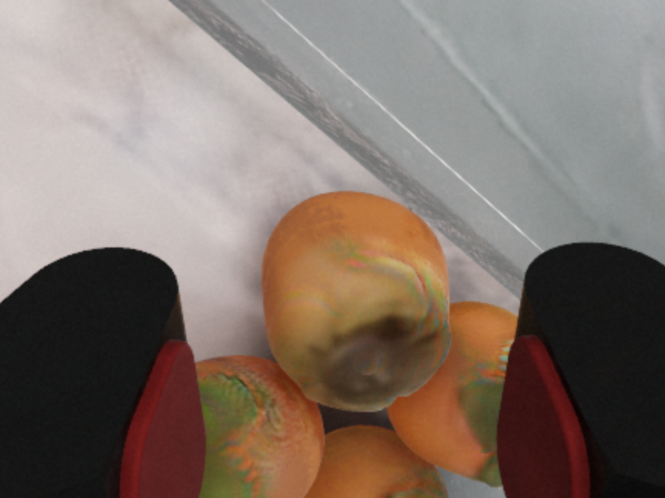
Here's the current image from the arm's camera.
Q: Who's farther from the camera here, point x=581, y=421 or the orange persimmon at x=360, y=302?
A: the orange persimmon at x=360, y=302
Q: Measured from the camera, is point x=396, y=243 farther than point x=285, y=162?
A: no
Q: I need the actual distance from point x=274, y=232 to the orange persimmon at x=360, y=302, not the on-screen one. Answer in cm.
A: roughly 3.3cm
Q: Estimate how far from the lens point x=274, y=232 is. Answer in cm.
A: roughly 18.7cm
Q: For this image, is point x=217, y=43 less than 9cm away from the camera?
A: no
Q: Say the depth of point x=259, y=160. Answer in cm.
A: roughly 19.6cm
